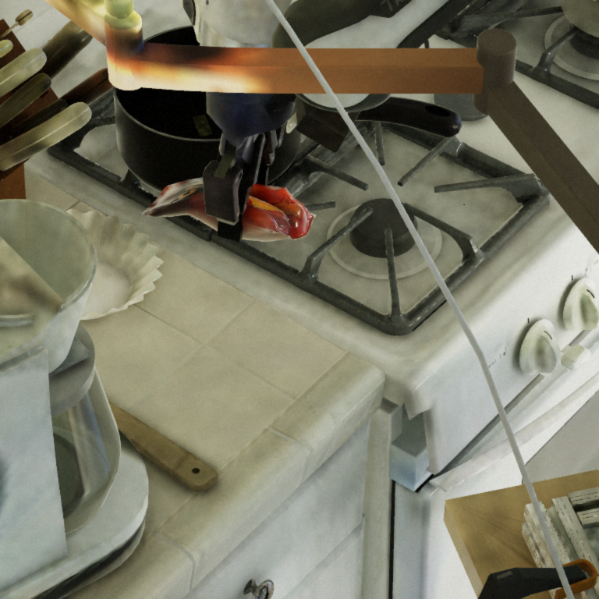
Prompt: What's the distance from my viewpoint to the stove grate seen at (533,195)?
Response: The depth is 2.4 m.

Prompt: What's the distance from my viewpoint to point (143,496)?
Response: The depth is 2.1 m.

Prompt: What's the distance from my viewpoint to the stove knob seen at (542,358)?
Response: The depth is 2.4 m.

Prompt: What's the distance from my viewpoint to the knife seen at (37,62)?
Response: The depth is 2.1 m.

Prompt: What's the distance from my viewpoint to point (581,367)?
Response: The depth is 2.5 m.

